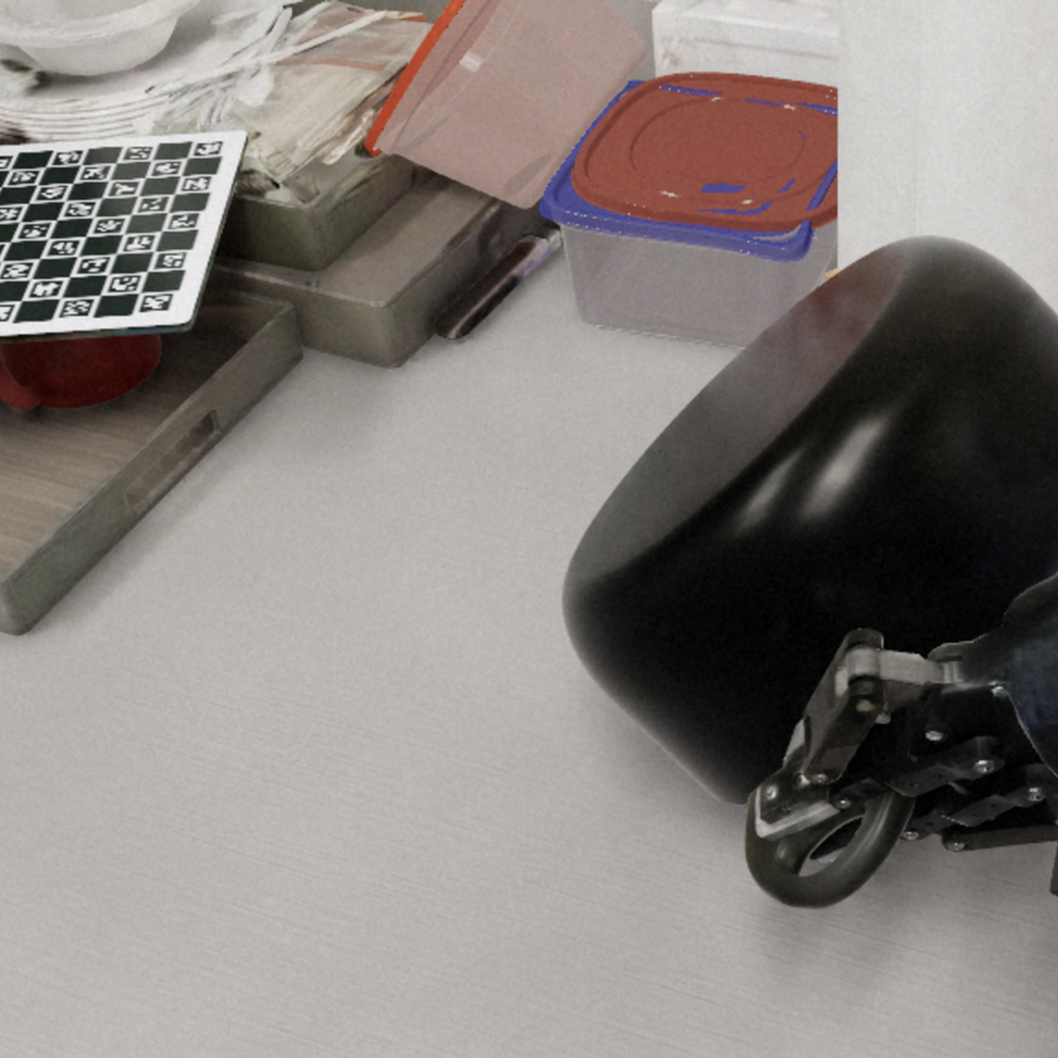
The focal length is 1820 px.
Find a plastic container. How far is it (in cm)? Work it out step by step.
Pixel: (557, 59)
Edges: (439, 40), (582, 135)
Size in pixels = sqrt((582 - 439)**2 + (135 - 40)**2) = 172 px
Real size ~ 9.6 cm
Distance = focal length * real size / size in pixels = 1820 * 9.6 / 172 = 101.6 cm
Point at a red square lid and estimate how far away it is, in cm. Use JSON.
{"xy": [761, 144], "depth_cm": 107.1}
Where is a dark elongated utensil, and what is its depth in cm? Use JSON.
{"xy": [500, 281], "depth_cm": 110.2}
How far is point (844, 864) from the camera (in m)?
0.608
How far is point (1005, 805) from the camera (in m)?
0.605
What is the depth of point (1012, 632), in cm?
56.0
